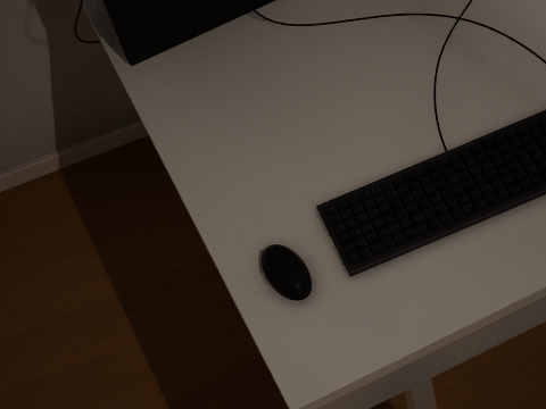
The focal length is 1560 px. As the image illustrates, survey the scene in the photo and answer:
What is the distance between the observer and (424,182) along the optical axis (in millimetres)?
2393

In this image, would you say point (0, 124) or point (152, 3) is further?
point (0, 124)

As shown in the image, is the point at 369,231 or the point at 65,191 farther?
the point at 65,191

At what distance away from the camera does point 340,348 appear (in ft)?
7.511

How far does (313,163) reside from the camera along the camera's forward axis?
246.9 cm

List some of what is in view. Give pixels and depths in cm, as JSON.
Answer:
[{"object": "mouse", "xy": [294, 277], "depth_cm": 232.8}]

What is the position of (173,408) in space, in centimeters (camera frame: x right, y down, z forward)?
(-19.6, 40.2, 307.8)

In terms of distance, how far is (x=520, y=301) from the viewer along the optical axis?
7.505 feet

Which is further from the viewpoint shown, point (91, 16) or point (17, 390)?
point (17, 390)

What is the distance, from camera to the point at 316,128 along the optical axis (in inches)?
98.55

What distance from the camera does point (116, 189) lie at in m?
3.379

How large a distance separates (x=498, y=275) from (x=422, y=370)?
183mm

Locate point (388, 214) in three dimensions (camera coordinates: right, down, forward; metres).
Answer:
(0.176, 0.015, 2.380)

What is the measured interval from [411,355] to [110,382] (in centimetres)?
101.9

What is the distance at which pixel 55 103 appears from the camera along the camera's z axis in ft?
10.742

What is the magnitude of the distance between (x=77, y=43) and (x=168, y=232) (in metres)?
0.446

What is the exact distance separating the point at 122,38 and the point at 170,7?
9.4cm

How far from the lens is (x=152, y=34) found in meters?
2.589
